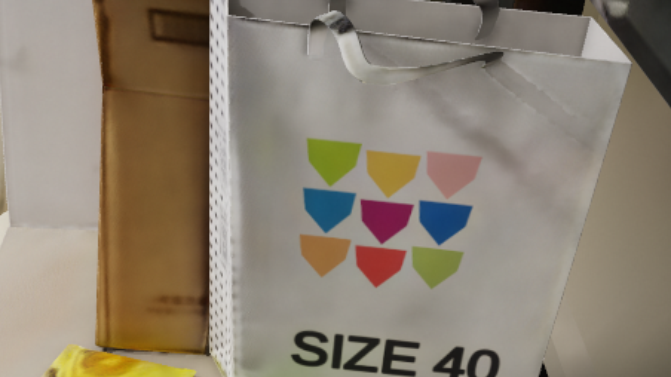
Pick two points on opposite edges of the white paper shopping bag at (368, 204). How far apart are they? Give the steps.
Physical size ≈ 32.4 cm
Edge pixels: (209, 188), (583, 226)
Apparent size = √((583 − 209)² + (226 − 188)²) = 376 px
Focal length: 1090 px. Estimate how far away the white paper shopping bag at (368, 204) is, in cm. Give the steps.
Distance from the camera = focal length × physical size / apparent size = 1090 × 32.4 / 376 = 93.9 cm
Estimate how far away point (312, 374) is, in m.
1.02
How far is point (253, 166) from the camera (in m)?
0.89
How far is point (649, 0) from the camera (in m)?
0.75
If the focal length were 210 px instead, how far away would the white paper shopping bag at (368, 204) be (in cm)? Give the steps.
Distance from the camera = focal length × physical size / apparent size = 210 × 32.4 / 376 = 18.1 cm
